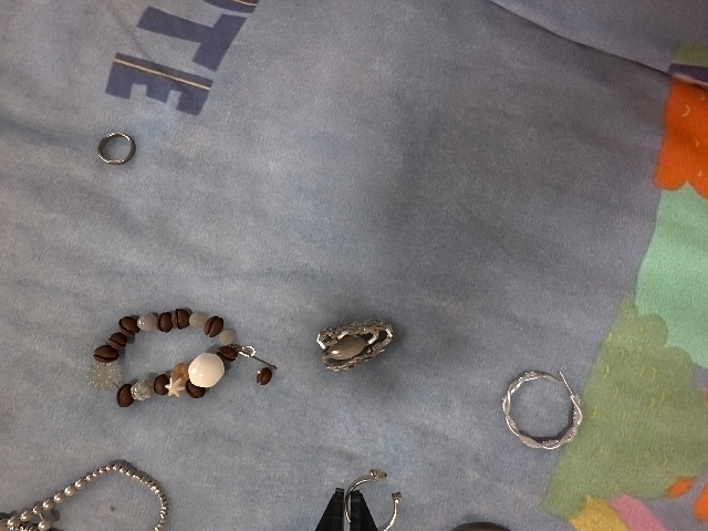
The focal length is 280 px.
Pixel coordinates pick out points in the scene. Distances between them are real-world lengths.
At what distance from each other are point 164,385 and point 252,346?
0.049 metres

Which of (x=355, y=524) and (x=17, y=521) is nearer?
(x=355, y=524)

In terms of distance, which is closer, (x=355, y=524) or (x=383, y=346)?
(x=355, y=524)

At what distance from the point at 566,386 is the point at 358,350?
114 millimetres

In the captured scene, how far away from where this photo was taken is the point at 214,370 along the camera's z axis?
5.82 inches

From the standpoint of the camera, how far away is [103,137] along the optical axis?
0.163 meters

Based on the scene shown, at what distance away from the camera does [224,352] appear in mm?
155

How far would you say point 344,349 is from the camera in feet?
0.505

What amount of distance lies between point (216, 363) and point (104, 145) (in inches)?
5.60

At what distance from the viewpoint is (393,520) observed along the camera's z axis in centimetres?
10.3

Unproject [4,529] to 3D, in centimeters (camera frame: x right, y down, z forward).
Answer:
(-18.3, 13.8, 14.8)

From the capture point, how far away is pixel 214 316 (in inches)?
6.26

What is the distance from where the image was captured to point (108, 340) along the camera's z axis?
0.155m

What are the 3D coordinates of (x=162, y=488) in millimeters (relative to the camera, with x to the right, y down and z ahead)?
(-103, 119, 152)

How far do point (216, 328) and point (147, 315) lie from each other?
39mm

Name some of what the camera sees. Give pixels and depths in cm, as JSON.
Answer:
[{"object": "silver twisted hoop", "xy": [568, 437], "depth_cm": 15.1}, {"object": "silver metal jewelry", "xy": [351, 349], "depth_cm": 15.3}, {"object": "brown beaded bracelet", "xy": [103, 362], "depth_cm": 15.5}, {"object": "silver beaded necklace", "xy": [60, 495], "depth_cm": 14.8}, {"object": "silver open ring", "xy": [375, 474], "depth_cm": 10.4}, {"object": "small silver ring", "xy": [118, 163], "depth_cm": 16.2}]

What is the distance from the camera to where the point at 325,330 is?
6.42 inches
